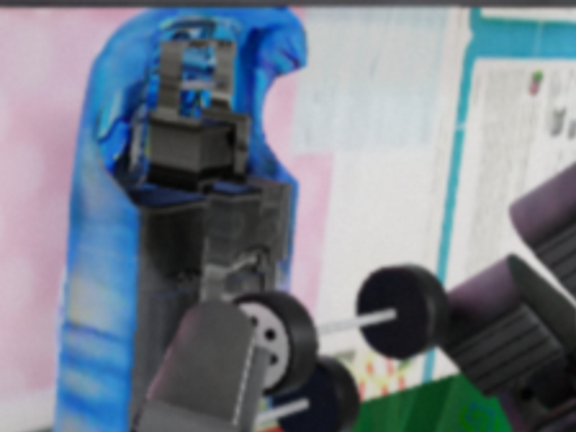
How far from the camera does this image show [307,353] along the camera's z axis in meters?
0.312

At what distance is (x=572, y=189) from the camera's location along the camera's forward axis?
33.7cm

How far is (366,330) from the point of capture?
0.357m

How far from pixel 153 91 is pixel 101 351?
5.4cm

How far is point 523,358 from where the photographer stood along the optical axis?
353mm

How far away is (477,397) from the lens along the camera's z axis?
101.2cm

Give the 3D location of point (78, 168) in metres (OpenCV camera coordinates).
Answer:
(-0.041, -0.009, 0.334)

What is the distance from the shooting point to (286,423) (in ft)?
1.224

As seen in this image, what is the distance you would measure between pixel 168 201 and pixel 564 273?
0.081 meters

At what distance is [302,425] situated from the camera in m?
0.371

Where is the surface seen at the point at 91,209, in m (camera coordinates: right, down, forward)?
(-0.039, -0.001, 0.333)

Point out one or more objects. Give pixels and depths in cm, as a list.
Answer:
- black wheel axle (410, 309): 35.1 cm

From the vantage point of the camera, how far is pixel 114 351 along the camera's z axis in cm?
33.4
